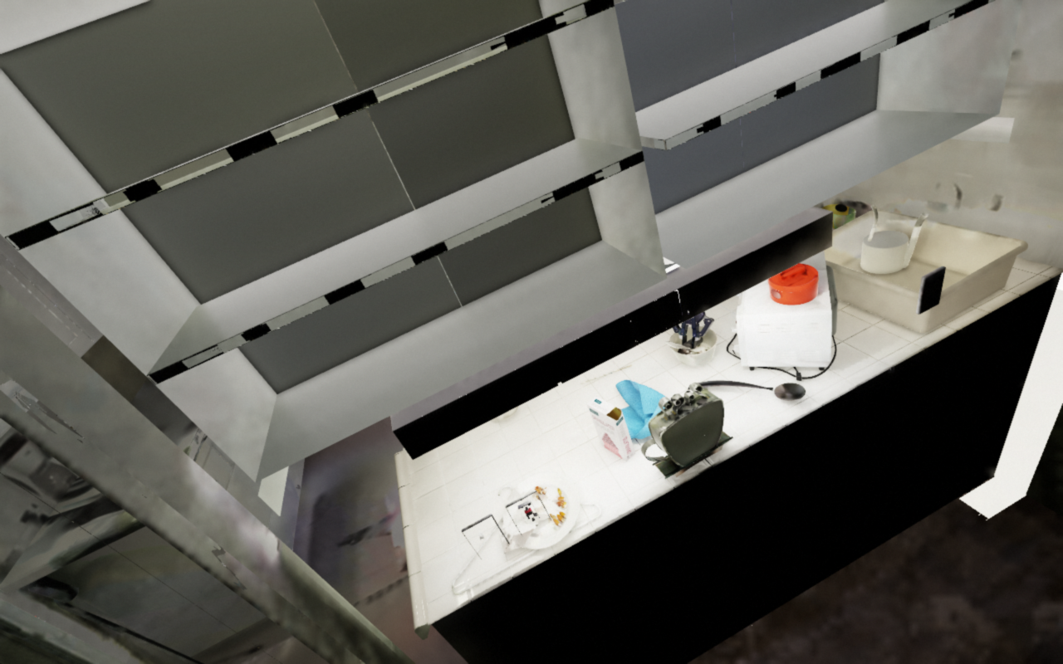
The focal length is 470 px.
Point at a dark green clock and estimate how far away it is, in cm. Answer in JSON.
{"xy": [681, 432], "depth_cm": 109.6}
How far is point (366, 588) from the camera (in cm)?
229.4
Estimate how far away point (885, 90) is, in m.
1.169
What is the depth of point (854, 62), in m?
0.814
